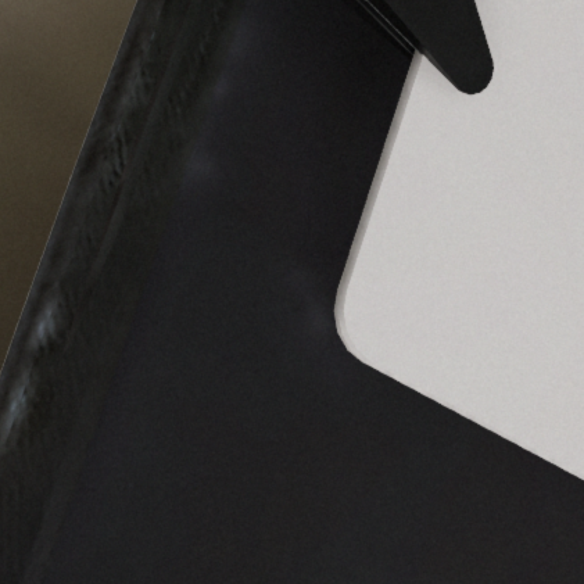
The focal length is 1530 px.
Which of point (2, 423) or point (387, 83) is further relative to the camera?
point (387, 83)

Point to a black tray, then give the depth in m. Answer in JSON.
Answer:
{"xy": [186, 28], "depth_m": 0.366}

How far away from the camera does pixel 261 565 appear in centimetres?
35.2

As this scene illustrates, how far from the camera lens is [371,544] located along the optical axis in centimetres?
35.0

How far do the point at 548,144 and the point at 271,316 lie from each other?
0.120m

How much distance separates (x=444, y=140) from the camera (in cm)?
24.9

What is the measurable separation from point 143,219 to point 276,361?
1.86 inches

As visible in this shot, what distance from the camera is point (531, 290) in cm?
26.0

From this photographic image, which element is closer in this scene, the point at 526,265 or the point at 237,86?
the point at 526,265

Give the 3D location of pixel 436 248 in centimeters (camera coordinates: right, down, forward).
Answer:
(2.4, -0.7, 25.1)

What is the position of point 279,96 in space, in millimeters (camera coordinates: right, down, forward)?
(-3, -48, 375)

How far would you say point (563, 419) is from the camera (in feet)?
0.872

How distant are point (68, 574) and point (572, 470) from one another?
0.452 ft

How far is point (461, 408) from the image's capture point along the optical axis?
0.257 meters

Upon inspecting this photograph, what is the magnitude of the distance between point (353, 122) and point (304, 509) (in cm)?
9.4

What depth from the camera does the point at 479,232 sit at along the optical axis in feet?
0.834

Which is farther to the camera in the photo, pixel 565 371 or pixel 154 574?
pixel 154 574

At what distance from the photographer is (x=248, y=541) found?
35.3cm
